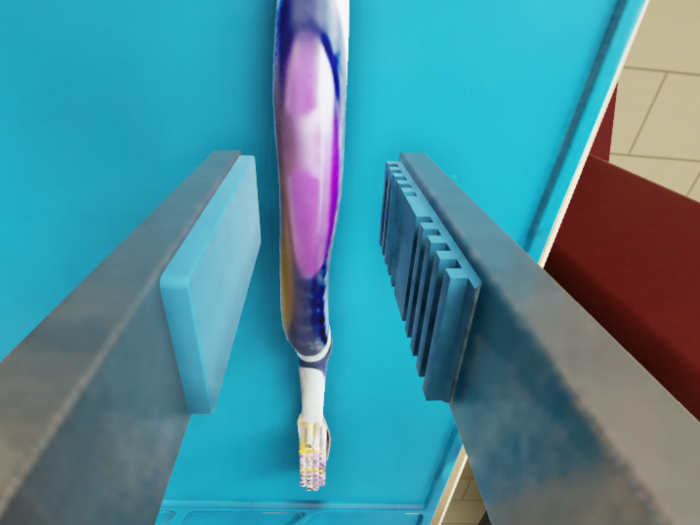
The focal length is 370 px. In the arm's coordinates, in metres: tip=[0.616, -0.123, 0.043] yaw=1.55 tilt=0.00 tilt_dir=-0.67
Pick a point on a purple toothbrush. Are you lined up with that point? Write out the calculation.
Purple toothbrush: pixel (308, 126)
Where the gripper would land: (320, 186)
Error right in the picture ≈ -0.002 m
Error up in the picture ≈ 0.015 m
Picture right, in the arm's axes = (cos(yaw), sin(yaw)) = (cos(1.55), sin(1.55)) = (0.021, 1.000)
Picture up, in the arm's axes = (-sin(yaw), cos(yaw)) = (-1.000, 0.021)
Move = error right × picture right + error up × picture up = -0.002 × (0.021, 1.000) + 0.015 × (-1.000, 0.021) = (-0.015, -0.002) m
Goal = tip + move = (0.616, -0.123) + (-0.015, -0.002) = (0.601, -0.125) m
Distance to move = √((-0.015)² + (-0.002)²) = 0.015 m
Lined up (within 0.02 m)? 0.015 < 0.02, so yes
